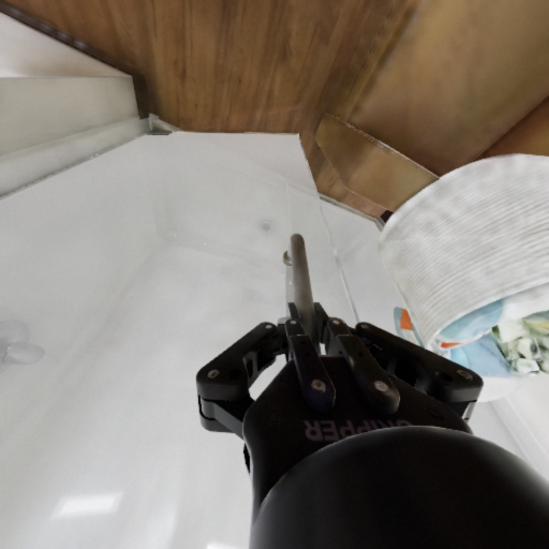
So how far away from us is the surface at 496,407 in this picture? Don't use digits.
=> fifty-six centimetres
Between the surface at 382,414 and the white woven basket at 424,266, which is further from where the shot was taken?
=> the white woven basket at 424,266
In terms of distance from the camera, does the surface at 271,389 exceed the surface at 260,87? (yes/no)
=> no
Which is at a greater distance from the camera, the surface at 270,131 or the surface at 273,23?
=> the surface at 270,131
